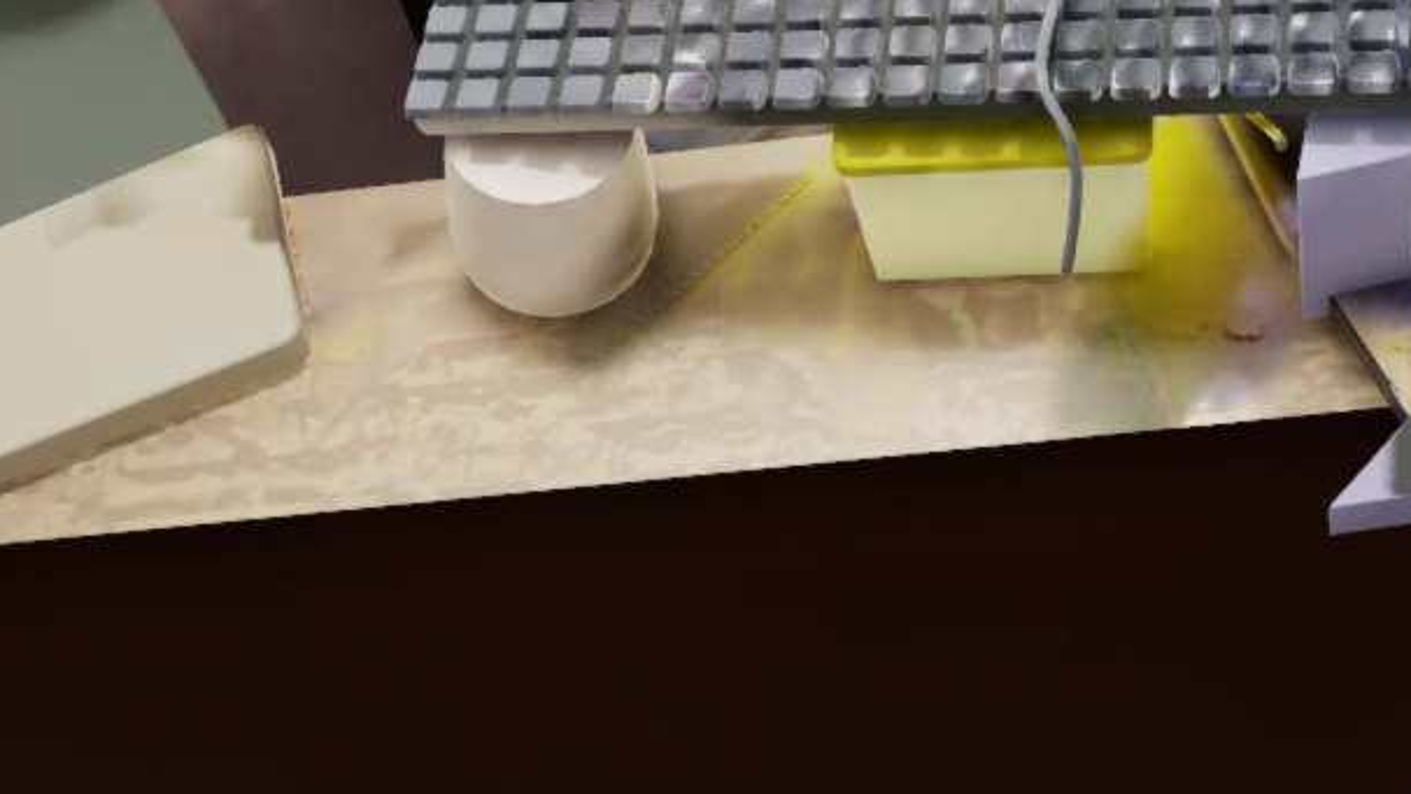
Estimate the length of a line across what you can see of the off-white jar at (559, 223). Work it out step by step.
True size ≈ 8.0 cm
Edges: (449, 226), (656, 221)
Size in pixels = √((656 − 449)² + (226 − 221)²) = 207 px
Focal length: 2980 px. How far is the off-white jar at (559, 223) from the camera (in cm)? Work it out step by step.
Distance from the camera = focal length × true size / size in pixels = 2980 × 8.0 / 207 = 115.2 cm
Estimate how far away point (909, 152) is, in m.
1.073
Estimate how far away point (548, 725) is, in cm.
127.6
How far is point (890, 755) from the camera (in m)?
1.297
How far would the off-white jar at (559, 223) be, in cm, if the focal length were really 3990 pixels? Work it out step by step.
Distance from the camera = focal length × true size / size in pixels = 3990 × 8.0 / 207 = 154.2 cm
